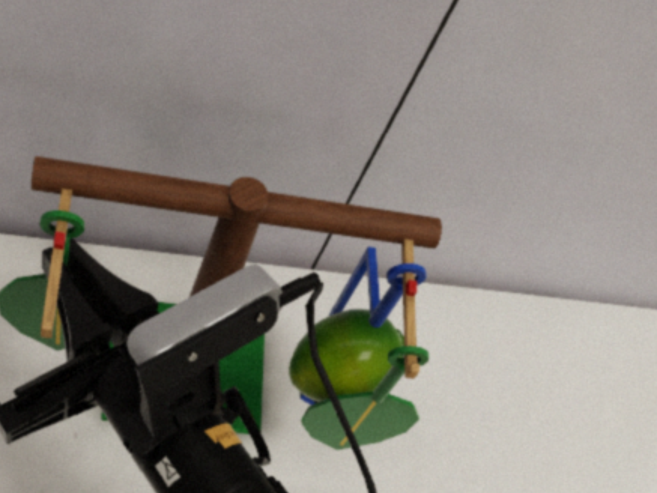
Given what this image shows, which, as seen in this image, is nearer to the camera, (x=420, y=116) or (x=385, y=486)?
(x=420, y=116)

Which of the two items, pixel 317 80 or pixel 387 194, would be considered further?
pixel 387 194

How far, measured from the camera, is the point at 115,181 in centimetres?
59.7

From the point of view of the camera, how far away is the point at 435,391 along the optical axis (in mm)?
896

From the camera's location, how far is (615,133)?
762 mm

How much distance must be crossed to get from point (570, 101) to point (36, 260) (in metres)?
0.454

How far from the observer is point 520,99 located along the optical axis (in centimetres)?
72.9

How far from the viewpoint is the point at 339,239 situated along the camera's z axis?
90.5 centimetres

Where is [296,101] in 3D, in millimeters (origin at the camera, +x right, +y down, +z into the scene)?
(-22, -103, 730)

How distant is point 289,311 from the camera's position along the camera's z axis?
0.897 m

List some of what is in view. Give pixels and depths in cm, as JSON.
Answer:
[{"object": "tree", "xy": [187, 194], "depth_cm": 60.6}]

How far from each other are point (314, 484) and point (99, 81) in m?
0.362

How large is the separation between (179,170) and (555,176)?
0.300 meters

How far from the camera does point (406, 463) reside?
85.5 cm

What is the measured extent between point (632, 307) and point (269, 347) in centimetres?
37.7

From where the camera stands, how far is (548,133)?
763 millimetres

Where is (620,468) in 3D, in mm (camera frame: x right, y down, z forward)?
(268, 203, 908)

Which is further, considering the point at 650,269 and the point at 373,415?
the point at 650,269
